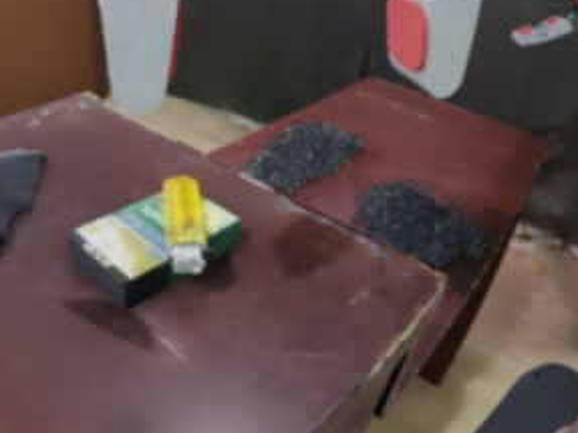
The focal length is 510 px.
more distant of the yellow lighter seen at (180, 222) / the spot at pixel (385, 401)	The spot at pixel (385, 401).
distance camera to the green cigarette pack seen at (137, 268)	28.5 cm.
the spot at pixel (258, 164) camera distance	75.1 cm.
